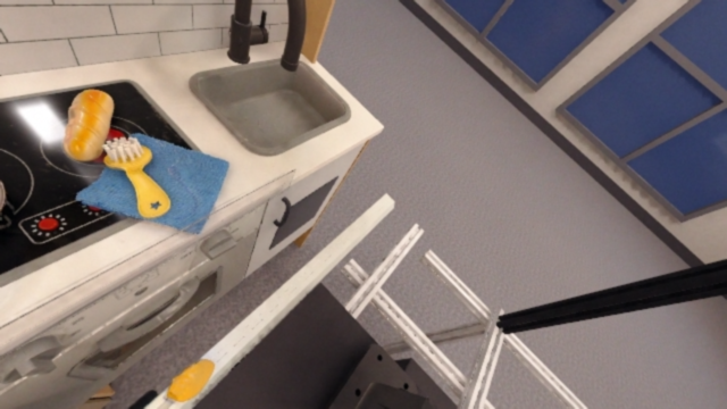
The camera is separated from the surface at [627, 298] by twenty-nine centimetres.
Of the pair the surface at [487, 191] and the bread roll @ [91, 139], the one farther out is the surface at [487, 191].
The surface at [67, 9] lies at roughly thirty centimetres from the camera.
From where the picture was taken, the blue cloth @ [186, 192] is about thirty-one centimetres away.
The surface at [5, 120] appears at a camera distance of twenty-eight centimetres.
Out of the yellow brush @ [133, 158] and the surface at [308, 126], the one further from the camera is the surface at [308, 126].
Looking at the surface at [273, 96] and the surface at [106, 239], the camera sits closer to the surface at [106, 239].
